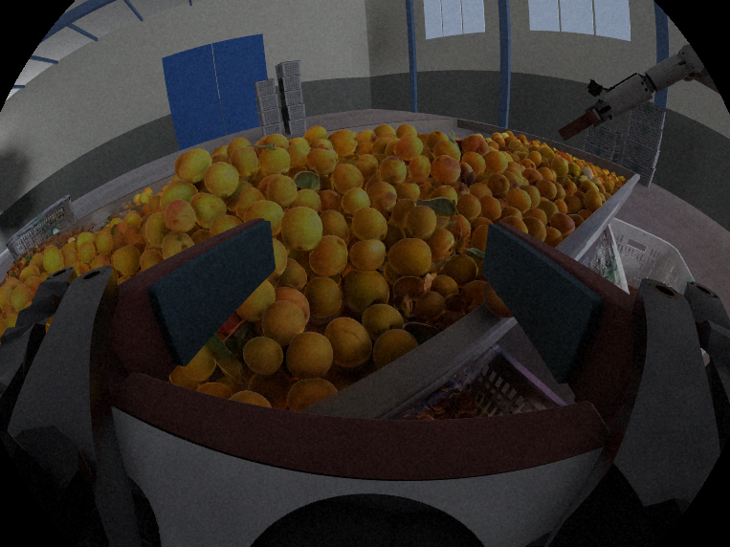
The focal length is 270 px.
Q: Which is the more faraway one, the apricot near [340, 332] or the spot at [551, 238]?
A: The spot at [551, 238]
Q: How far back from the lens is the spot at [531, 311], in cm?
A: 5.8 centimeters
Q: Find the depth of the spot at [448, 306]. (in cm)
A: 24.0 centimeters
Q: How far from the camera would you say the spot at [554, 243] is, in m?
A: 0.289 meters
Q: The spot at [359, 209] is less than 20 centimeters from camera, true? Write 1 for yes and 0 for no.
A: 0
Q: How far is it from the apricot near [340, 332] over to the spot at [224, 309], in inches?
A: 5.7 inches
